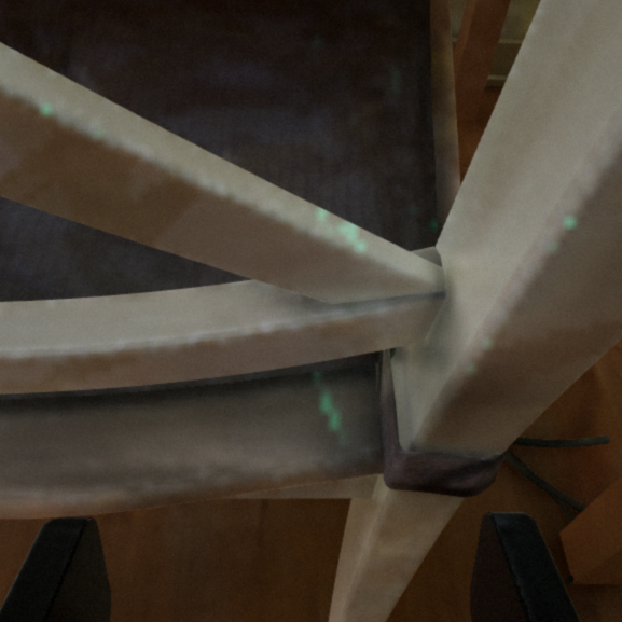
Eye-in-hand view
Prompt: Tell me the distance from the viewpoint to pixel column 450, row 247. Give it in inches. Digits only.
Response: 6.6

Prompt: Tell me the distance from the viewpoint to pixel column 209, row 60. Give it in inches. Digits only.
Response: 13.4

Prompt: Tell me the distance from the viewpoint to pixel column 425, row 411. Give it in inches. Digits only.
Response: 7.5

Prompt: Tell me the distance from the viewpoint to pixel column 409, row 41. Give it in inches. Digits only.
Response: 14.4

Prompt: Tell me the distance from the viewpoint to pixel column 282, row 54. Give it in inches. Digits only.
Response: 13.6

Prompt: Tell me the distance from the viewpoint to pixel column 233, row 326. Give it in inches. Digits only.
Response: 6.4

